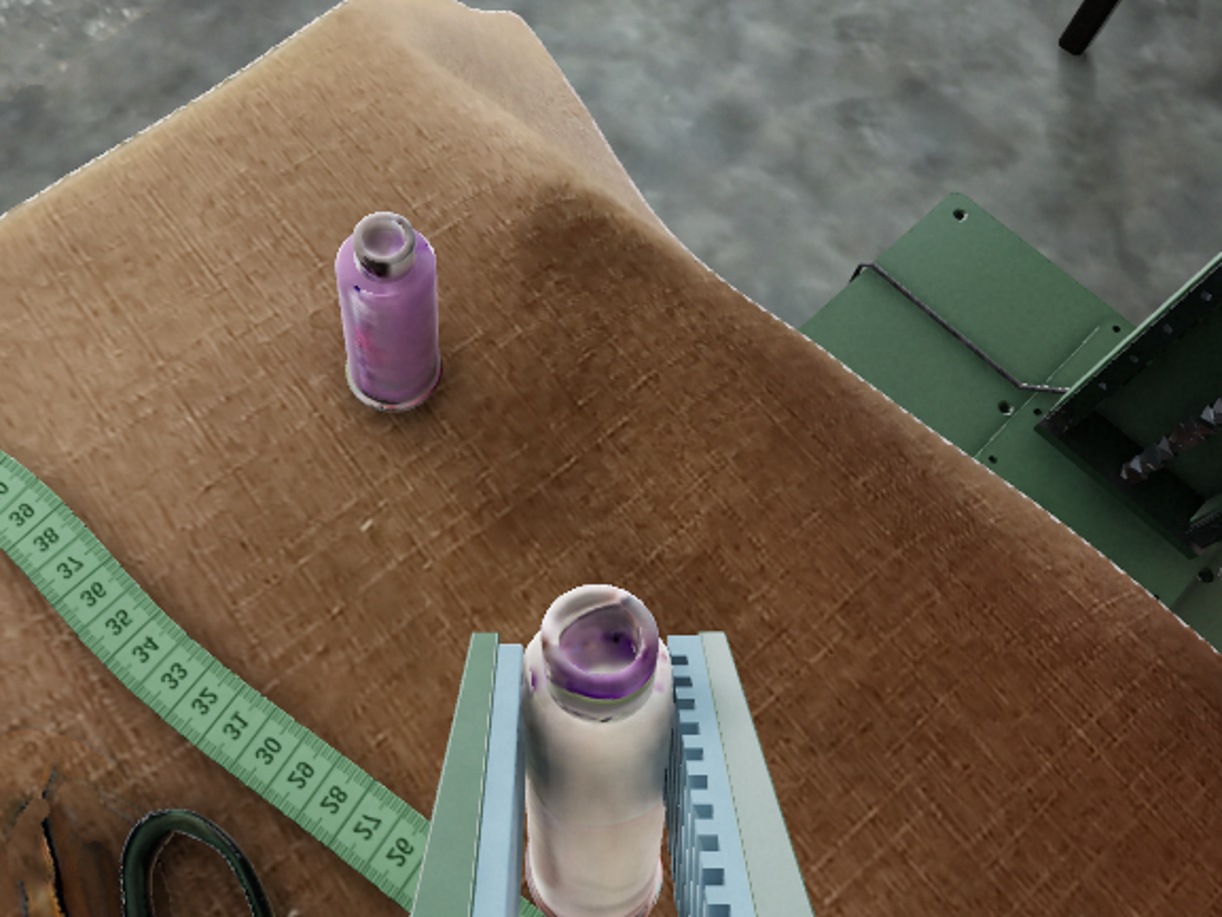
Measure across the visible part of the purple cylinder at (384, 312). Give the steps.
Real size: about 2.4 cm
Edge pixels: (341, 315), (438, 309)
Apparent size = sqrt((438 - 341)^2 + (315 - 309)^2) = 97 px
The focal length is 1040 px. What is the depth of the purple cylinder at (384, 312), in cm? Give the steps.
Distance from the camera = focal length * real size / apparent size = 1040 * 2.4 / 97 = 25.7 cm
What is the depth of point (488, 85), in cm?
36.3
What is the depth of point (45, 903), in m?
0.24
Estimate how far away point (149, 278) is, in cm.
30.9
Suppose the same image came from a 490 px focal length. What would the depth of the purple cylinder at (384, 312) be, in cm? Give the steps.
Distance from the camera = focal length * real size / apparent size = 490 * 2.4 / 97 = 12.1 cm
